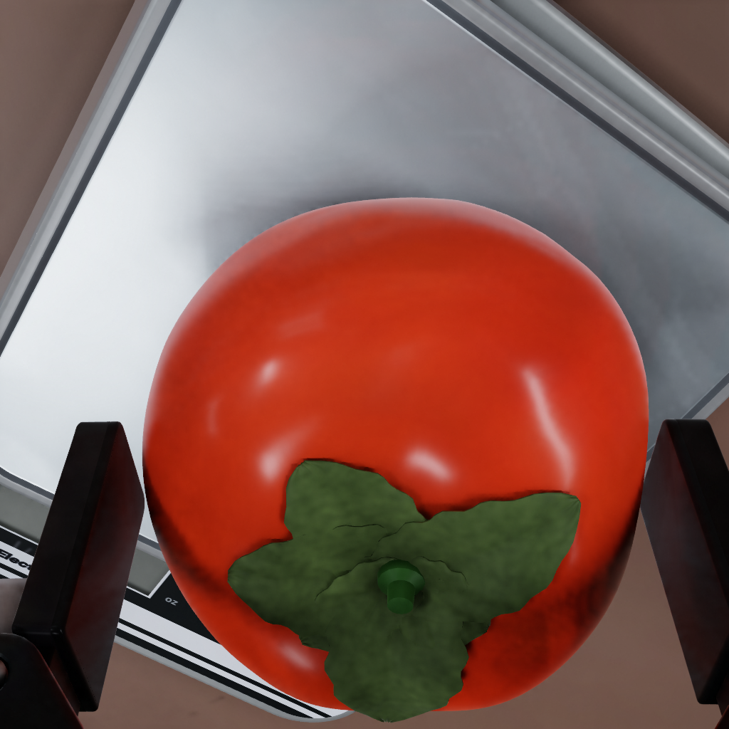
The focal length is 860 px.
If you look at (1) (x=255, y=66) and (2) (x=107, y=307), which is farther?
(2) (x=107, y=307)

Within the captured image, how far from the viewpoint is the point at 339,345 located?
4.40 inches

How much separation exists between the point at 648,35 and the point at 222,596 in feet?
0.481

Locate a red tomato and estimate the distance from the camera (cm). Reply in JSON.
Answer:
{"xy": [300, 507], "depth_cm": 11.9}

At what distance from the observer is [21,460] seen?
0.196m

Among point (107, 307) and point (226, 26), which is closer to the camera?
point (226, 26)

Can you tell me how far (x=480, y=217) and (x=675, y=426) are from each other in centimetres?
4.6

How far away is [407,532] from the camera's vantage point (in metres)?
0.123

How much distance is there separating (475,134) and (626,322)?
0.051m

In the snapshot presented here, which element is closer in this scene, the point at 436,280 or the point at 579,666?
the point at 436,280

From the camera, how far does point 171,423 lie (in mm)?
124

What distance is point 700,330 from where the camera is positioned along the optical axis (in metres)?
0.179

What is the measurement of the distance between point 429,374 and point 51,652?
0.061 metres

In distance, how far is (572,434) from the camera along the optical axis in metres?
0.117

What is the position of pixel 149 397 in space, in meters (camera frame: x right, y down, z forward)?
(-0.034, 0.005, 0.135)

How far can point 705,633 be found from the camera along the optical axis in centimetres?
12.2

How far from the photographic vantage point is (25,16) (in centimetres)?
18.6

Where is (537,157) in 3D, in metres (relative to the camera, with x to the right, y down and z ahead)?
(0.032, -0.039, 0.161)
